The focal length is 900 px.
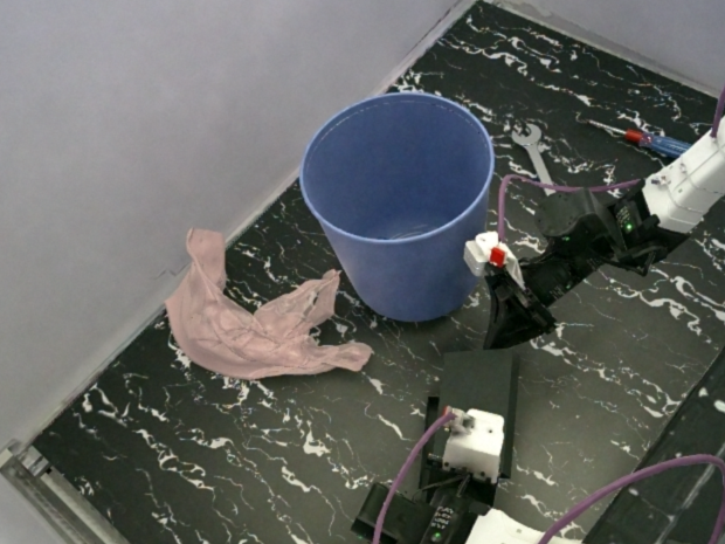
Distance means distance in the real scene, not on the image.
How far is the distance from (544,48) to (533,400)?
0.675 metres

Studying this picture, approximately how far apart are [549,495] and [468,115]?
0.498m

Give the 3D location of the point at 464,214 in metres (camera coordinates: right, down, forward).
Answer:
(0.123, -0.069, 1.074)

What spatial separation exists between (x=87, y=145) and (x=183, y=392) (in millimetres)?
384

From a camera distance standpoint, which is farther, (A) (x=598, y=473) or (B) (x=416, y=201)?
(B) (x=416, y=201)

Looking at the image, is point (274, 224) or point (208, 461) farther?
point (274, 224)

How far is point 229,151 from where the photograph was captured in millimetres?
1382

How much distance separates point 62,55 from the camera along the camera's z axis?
1.061 metres

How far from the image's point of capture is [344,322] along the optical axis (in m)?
1.331

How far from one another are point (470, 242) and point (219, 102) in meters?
0.466

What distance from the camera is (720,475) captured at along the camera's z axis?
3.665 ft

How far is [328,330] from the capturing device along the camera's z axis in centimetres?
132.8

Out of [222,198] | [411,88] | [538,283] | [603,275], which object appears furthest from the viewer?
[411,88]

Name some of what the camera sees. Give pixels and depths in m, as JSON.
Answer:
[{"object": "pink crumpled sheet", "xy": [289, 316], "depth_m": 1.282}, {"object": "blue trash bin", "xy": [392, 198], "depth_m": 1.352}, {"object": "silver wrench", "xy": [532, 144], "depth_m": 1.448}]

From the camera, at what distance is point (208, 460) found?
49.01 inches

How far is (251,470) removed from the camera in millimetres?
1226

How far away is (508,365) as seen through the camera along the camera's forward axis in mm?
1120

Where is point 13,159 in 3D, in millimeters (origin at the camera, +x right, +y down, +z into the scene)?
(-419, -135, 1079)
